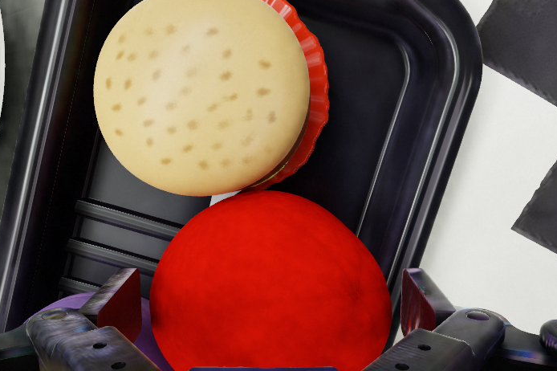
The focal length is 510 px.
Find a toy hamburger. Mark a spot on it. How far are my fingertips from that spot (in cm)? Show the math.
Where the fingertips would meet: at (272, 285), depth ≈ 17.5 cm
Toy hamburger: at (186, 57), depth ≈ 14.2 cm
Ahead = object depth - fingertip depth = 14.2 - 17.5 = -3.3 cm
Right of the fingertips ≈ -2.3 cm
Down from the fingertips ≈ -7.0 cm
Distance = sqrt(ahead^2 + right^2 + down^2) = sqrt((-3.3)^2 + (-2.3)^2 + (-7.0)^2) = 8.1 cm
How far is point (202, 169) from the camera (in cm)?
15.0
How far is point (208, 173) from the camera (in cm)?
15.1
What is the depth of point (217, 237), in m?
0.15
